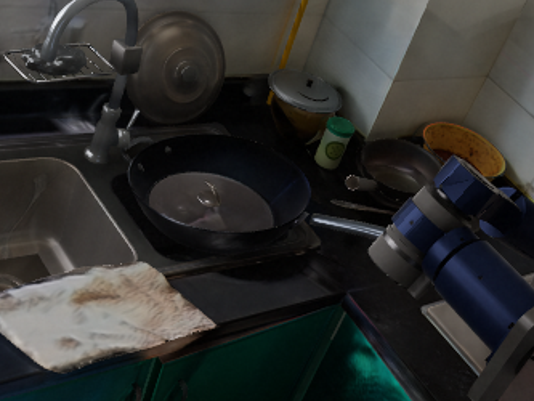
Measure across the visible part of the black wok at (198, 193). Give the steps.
Physical size ~ 33.1 cm
Edge pixels: (133, 193), (310, 193)
Size in the image = 310 - 133 = 177 px
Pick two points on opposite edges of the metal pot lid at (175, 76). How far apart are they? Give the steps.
Physical size ~ 23.4 cm
Edge pixels: (164, 126), (191, 13)
Size in the image = sqrt((191 - 164)**2 + (126 - 13)**2) = 116 px
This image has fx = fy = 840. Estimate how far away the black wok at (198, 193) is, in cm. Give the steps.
Distance = focal length * physical size / size in the image = 840 * 33.1 / 177 = 157.1 cm
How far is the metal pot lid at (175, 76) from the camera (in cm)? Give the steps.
Distance = focal length * physical size / size in the image = 840 * 23.4 / 116 = 169.4 cm
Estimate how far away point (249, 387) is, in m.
1.597
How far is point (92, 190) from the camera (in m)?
1.524
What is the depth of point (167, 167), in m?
1.655
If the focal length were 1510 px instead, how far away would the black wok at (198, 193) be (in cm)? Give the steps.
Distance = focal length * physical size / size in the image = 1510 * 33.1 / 177 = 282.4 cm
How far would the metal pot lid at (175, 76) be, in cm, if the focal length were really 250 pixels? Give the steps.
Distance = focal length * physical size / size in the image = 250 * 23.4 / 116 = 50.4 cm
